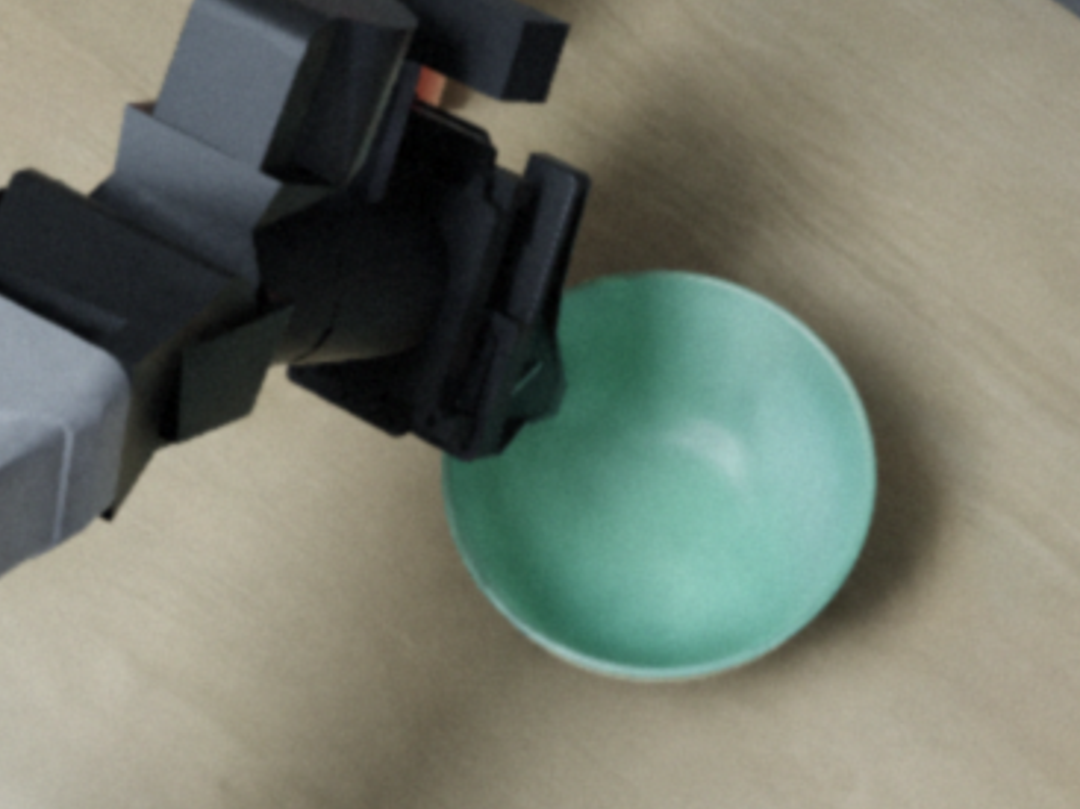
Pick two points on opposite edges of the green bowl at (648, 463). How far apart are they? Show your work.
True size ≈ 14.6 cm
Opposite edges: (543, 647), (795, 317)
Apparent size = √((795 − 543)² + (647 − 317)²) = 415 px
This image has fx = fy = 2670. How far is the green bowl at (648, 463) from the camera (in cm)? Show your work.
Distance = focal length × true size / apparent size = 2670 × 14.6 / 415 = 93.9 cm
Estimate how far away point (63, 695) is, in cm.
96.1
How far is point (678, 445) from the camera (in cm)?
99.4
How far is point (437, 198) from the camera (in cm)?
83.8
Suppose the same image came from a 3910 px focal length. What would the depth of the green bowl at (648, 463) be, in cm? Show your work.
Distance = focal length × true size / apparent size = 3910 × 14.6 / 415 = 137.6 cm
